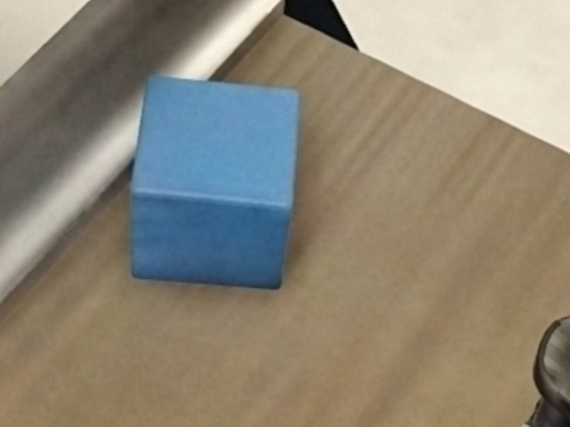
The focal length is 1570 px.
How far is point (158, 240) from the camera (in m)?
0.302
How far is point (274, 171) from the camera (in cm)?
29.7
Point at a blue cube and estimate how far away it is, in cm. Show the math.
Pixel: (193, 141)
Edge pixels: (204, 283), (220, 82)
Size in pixels = sqrt((220 - 204)**2 + (283 - 82)**2) = 202 px
True size ~ 4.0 cm
Distance = focal length * true size / size in pixels = 1570 * 4.0 / 202 = 31.1 cm
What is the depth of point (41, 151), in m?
0.319
